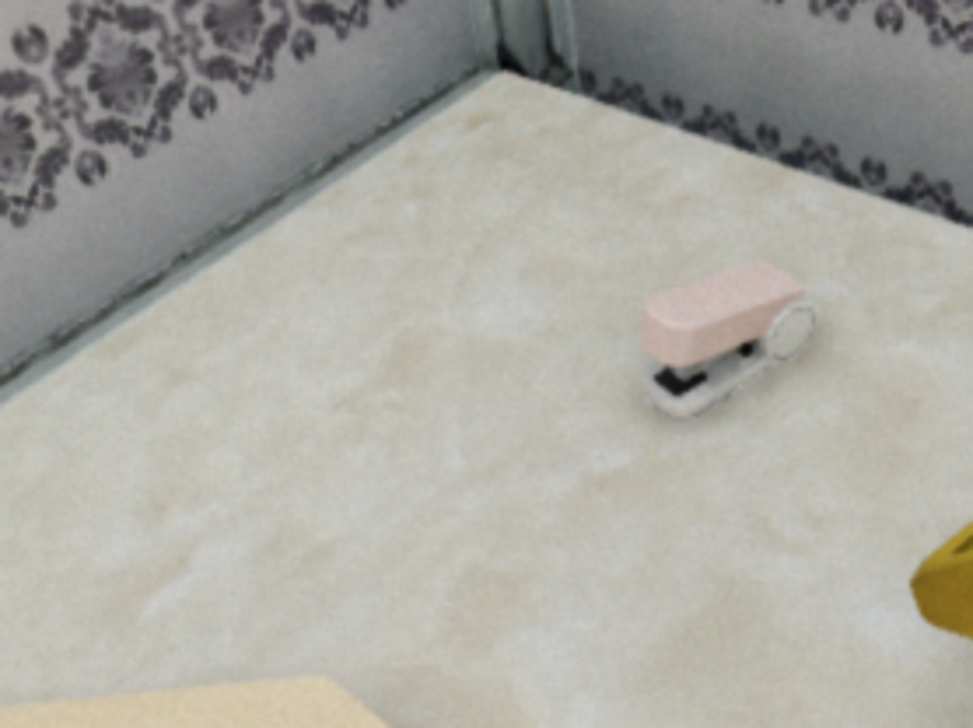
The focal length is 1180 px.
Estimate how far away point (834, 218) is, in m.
0.489
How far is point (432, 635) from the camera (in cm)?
36.1
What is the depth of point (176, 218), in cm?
54.3
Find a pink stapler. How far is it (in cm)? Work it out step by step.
Location: (687, 344)
Opposite edges: (640, 380), (795, 280)
Size in pixels = √((795 - 640)² + (380 - 280)²) = 184 px
Actual size ≈ 6.4 cm
Distance = focal length · actual size / size in pixels = 1180 · 6.4 / 184 = 41.0 cm
